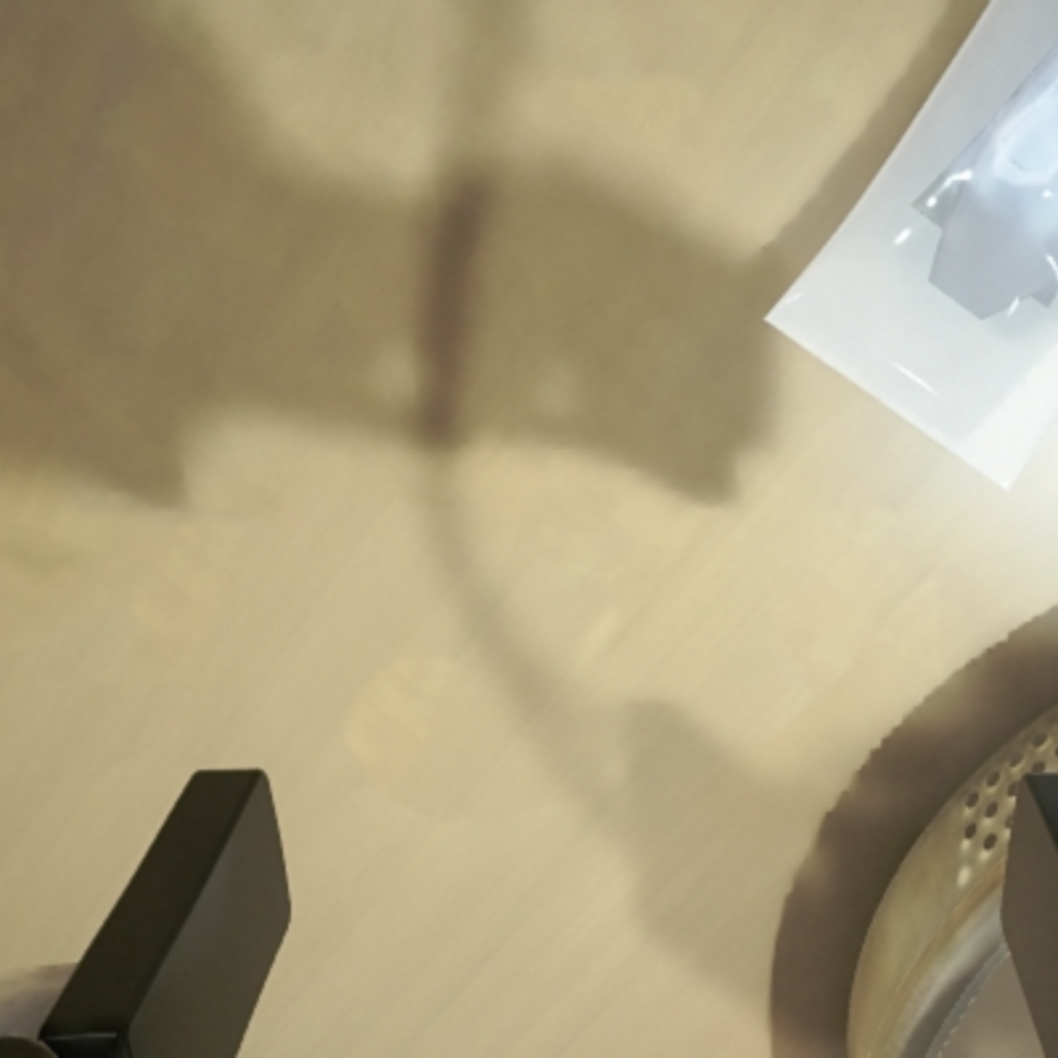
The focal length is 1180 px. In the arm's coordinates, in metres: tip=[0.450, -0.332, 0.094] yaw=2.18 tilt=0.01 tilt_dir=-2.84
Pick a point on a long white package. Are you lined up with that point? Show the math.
Long white package: at (987, 215)
Spot straight below the gripper: (649, 560)
Offset right in the picture ≈ 0.047 m
Offset up in the picture ≈ 0.060 m
Picture right, in the arm's axes = (cos(yaw), sin(yaw)) = (cos(2.18), sin(2.18)) = (-0.572, 0.820)
Picture up, in the arm's axes = (-sin(yaw), cos(yaw)) = (-0.820, -0.572)
Move = offset right × picture right + offset up × picture up = 0.047 × (-0.572, 0.820) + 0.060 × (-0.820, -0.572) = (-0.076, 0.004) m
Target = tip + move = (0.450, -0.332) + (-0.076, 0.004) = (0.374, -0.328) m
Distance to move = √((-0.076)² + 0.004²) = 0.076 m
Lined up (within 0.02 m)? 0.076 ≥ 0.02, so no
